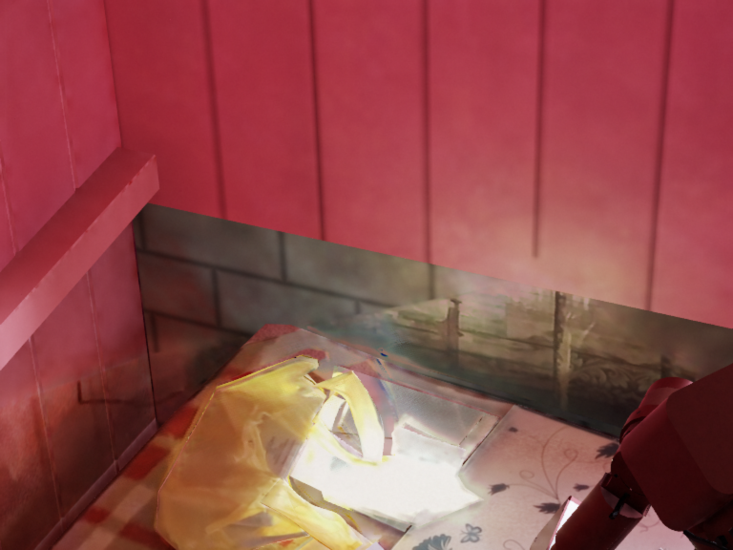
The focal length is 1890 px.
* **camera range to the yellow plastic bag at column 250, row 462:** 2.0 m
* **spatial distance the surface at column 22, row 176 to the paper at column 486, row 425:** 0.6 m
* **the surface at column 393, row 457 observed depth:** 2.1 m
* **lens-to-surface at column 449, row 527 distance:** 2.1 m
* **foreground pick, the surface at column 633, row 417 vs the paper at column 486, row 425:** The surface at column 633, row 417
